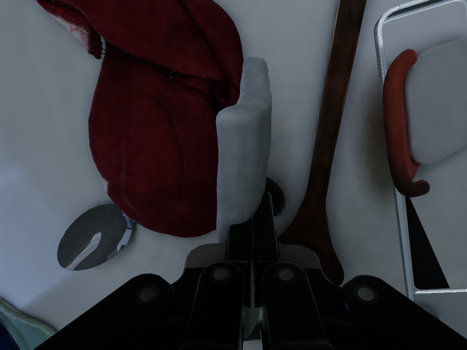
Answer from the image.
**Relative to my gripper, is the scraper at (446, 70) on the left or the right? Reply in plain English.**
Relative to my fingers, the scraper is on my right.

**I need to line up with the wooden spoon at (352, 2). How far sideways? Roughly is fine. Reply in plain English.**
The side offset from the fingertips to the wooden spoon at (352, 2) works out to 0.06 m right.

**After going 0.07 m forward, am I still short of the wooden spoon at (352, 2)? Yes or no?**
yes

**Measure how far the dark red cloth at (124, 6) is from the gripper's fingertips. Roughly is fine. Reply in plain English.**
The distance from the fingertips to the dark red cloth is 0.18 m.

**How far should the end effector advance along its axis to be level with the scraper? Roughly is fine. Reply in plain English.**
The forward offset of the scraper from the gripper's fingertips along the gripper's pointing direction is 0.09 m.

